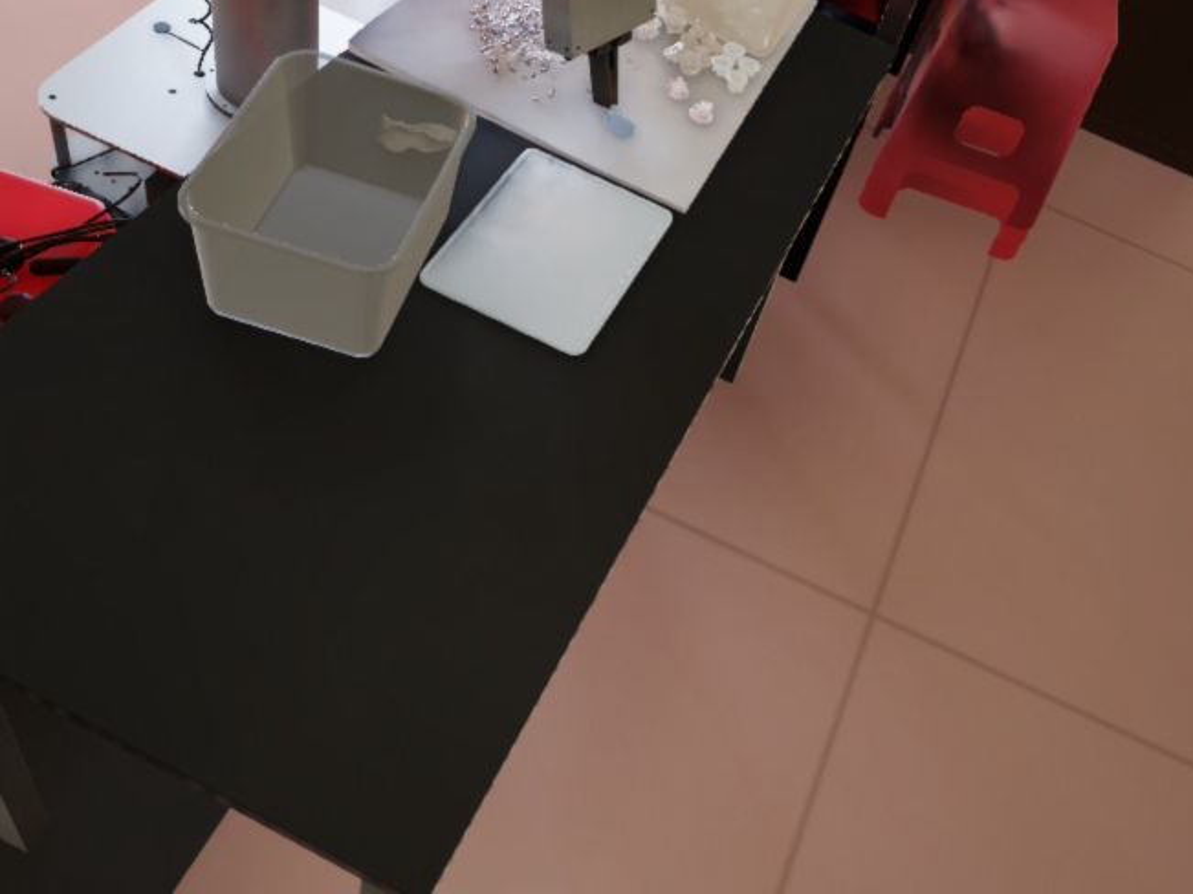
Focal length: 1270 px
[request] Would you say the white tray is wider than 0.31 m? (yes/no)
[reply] No.
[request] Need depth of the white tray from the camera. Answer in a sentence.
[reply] The depth is 1.41 m.
